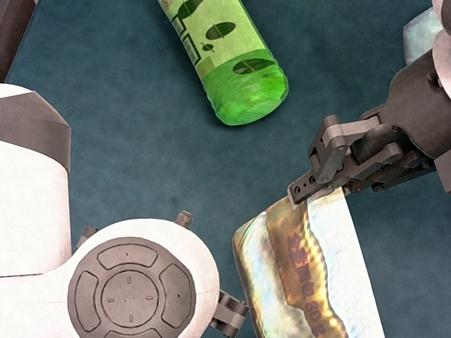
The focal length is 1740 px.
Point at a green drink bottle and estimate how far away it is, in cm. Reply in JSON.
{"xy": [246, 69], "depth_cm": 139.0}
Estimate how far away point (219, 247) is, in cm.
141.7
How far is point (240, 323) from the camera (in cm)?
120.9
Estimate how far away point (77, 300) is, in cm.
95.3
